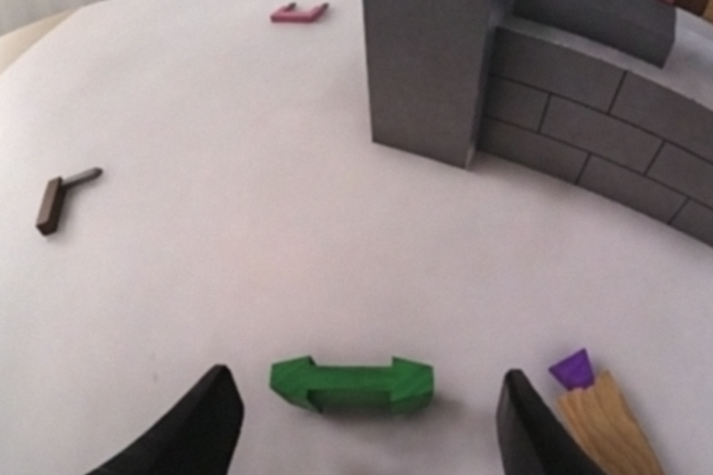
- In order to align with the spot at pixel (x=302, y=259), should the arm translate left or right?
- Left
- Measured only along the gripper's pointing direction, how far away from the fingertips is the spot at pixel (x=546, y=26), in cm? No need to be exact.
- Around 10 centimeters
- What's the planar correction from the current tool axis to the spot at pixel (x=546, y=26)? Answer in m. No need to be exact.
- Right: 0.07 meters, up: 0.11 meters
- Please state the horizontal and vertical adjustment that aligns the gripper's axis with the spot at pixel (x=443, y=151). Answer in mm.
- Right: 31 millimeters, up: 45 millimeters
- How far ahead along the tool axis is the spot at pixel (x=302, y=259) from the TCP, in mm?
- Around 73 millimeters
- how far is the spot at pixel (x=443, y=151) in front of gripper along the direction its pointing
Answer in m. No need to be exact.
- Around 0.12 meters
